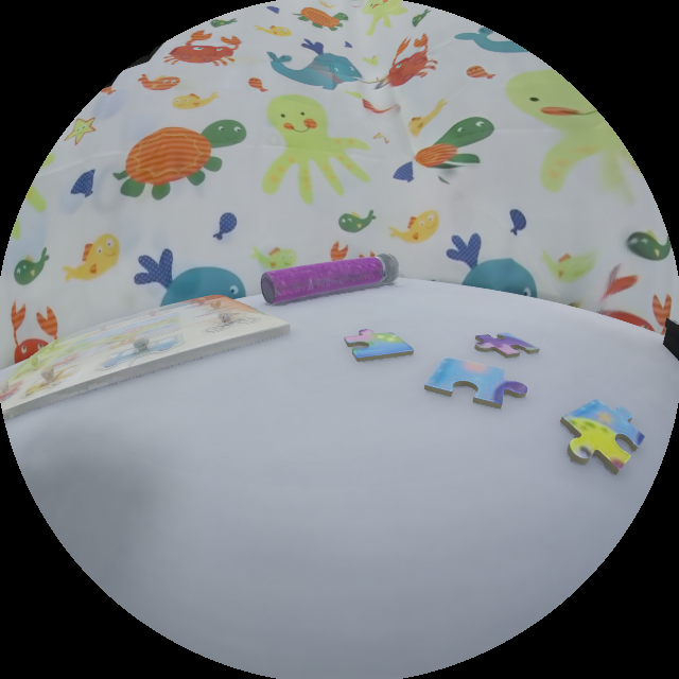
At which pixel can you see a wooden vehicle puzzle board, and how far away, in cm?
(76,353), 8.9 cm

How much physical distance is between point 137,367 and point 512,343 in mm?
211

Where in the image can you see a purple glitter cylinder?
(279, 292)

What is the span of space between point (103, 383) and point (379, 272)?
342mm

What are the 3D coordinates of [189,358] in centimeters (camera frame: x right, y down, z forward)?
(-8.5, 1.0, 11.6)

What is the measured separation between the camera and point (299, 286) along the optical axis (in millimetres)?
260

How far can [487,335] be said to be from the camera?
0.410 ft

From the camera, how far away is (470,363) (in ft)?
0.31

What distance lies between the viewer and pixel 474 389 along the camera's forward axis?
78mm

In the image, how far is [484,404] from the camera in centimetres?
6.9

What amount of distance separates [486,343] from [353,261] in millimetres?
236

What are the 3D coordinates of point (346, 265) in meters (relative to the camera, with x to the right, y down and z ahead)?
(0.009, -0.097, 0.302)

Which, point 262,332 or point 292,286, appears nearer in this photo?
point 262,332

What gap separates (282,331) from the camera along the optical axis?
151 mm

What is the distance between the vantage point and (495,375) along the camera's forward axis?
0.08 meters

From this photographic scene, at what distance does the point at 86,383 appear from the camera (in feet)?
0.25

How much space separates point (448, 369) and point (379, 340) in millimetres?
45

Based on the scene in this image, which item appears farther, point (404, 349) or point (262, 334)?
point (262, 334)

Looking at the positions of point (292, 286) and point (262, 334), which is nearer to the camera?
point (262, 334)
